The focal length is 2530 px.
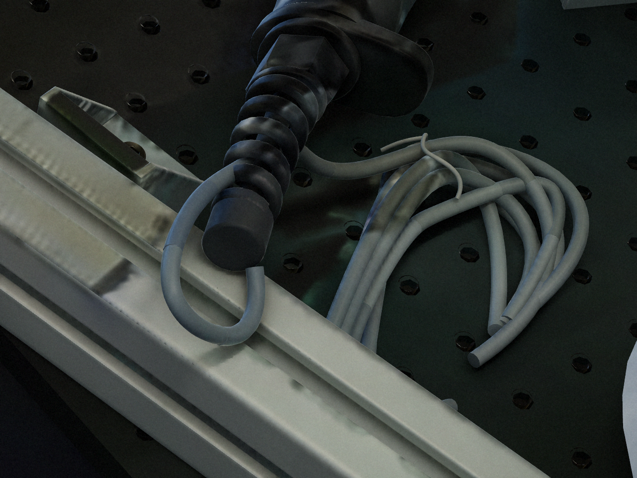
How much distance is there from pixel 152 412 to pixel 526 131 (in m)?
0.185

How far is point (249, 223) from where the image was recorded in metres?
0.681

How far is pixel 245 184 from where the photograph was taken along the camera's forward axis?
0.700m

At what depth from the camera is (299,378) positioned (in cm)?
68.9

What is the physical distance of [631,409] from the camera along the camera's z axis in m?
0.676

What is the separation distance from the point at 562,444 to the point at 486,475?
0.070 m

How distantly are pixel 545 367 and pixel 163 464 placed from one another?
125mm

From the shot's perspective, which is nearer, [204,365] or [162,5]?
[204,365]

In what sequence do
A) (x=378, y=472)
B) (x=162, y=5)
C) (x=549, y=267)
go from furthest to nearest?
(x=162, y=5) → (x=549, y=267) → (x=378, y=472)

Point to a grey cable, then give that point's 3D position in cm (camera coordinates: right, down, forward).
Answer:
(219, 179), at (-2.7, -1.6, 68.8)

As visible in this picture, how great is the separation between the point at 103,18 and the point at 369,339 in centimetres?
15.1

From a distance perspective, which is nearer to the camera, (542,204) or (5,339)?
(5,339)

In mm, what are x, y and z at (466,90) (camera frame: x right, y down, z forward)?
(48, -48, 820)

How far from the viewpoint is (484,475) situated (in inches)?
26.23

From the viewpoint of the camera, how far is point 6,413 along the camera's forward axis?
709mm

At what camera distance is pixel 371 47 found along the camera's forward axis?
0.744m

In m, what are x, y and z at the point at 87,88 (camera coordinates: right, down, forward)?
(-0.071, -0.046, 0.783)

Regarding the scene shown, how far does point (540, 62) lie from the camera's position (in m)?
0.837
